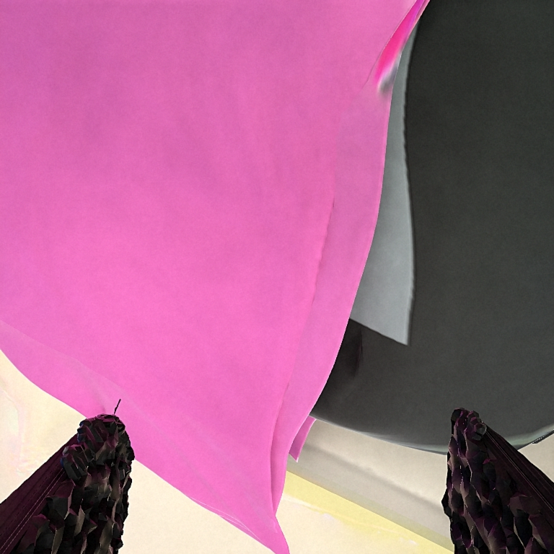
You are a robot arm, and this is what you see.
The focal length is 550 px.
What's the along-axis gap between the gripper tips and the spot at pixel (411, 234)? approx. 7.1 centimeters
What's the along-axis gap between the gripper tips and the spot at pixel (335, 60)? approx. 5.6 centimeters
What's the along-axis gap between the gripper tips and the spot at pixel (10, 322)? approx. 9.9 centimeters
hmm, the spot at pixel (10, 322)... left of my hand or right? left
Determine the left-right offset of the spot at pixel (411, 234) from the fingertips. right 3.7 centimeters
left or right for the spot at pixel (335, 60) right
